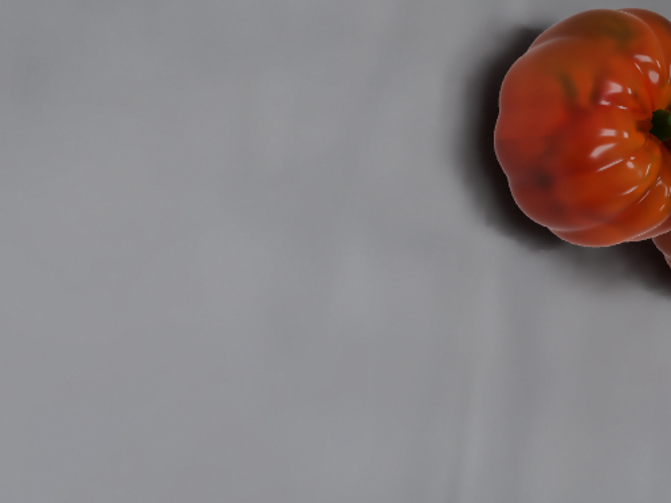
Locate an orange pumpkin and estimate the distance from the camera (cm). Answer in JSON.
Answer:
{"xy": [631, 89], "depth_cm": 40.9}

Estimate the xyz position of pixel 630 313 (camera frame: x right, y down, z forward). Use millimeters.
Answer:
(122, 25, 501)

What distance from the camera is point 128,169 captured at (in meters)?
0.37

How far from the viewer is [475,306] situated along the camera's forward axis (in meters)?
0.45

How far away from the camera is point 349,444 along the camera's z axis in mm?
419

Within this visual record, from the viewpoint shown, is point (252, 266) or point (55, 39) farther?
point (252, 266)

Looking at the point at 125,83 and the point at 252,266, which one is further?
the point at 252,266

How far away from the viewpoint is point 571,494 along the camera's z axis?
0.48m

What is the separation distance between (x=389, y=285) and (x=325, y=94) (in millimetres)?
72

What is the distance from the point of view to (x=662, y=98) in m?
0.42

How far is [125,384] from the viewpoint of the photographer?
0.37 meters

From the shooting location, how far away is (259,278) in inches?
15.60

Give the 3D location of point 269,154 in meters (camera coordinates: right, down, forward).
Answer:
(-0.022, -0.032, 0.397)

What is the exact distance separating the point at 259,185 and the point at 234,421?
7.9 centimetres

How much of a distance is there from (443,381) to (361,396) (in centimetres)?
3.8

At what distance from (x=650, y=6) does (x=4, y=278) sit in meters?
0.30

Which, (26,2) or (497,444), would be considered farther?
(497,444)

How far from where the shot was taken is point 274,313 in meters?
0.40
